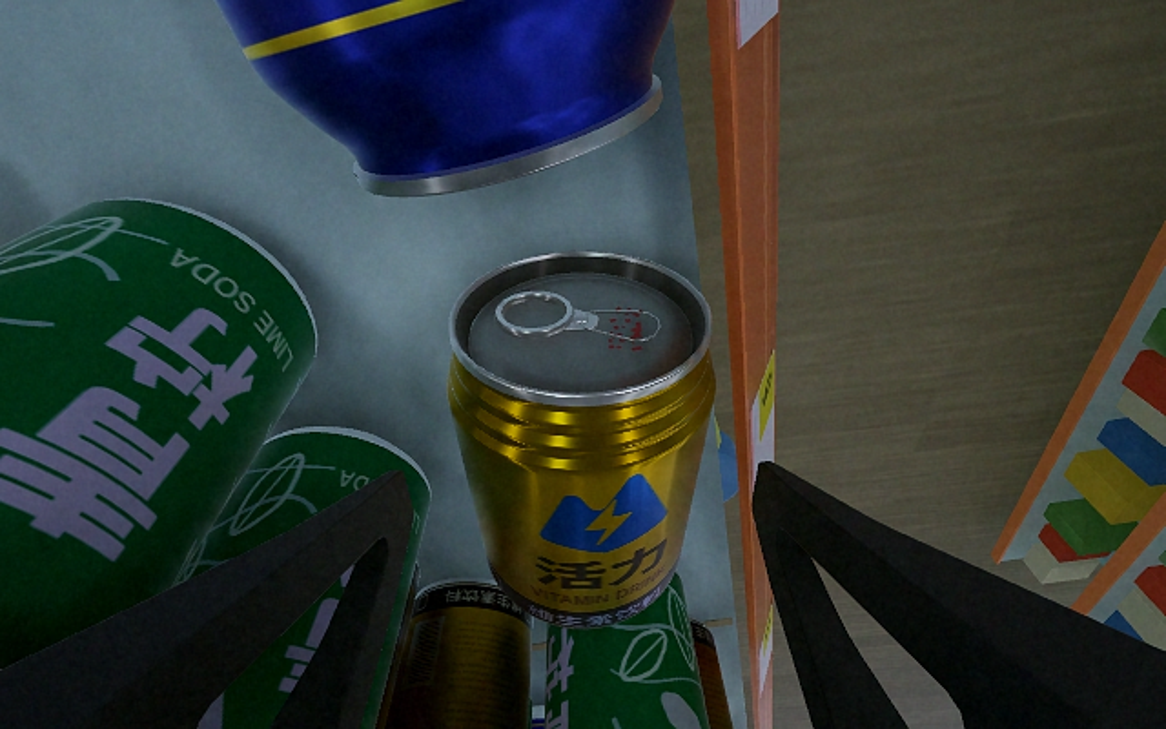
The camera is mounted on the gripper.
> the gold can at 572,531 broader than 2 cm
Yep
> Give an estimate of the overall length of the gold can at 572,531. Answer in centimetres.
10.4 cm
